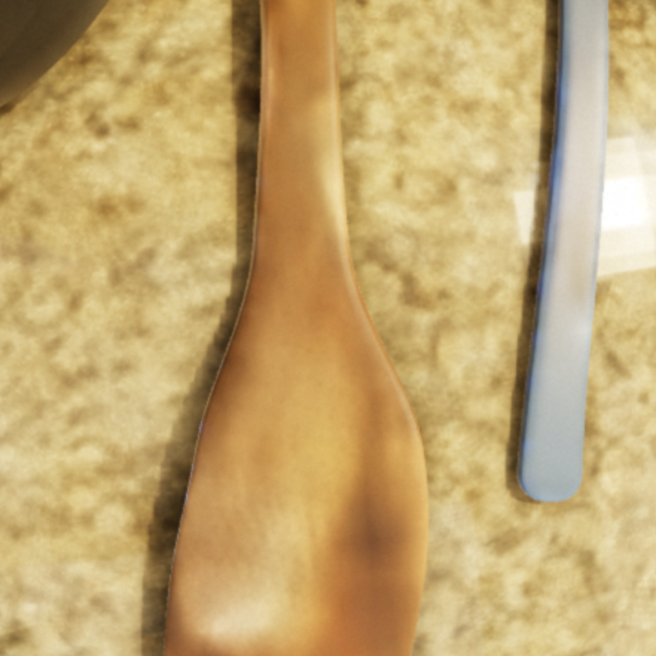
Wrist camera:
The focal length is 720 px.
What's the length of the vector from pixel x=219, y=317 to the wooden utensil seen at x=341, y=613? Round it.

8 centimetres

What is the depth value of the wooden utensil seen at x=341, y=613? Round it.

18 centimetres

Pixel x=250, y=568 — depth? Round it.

18 centimetres

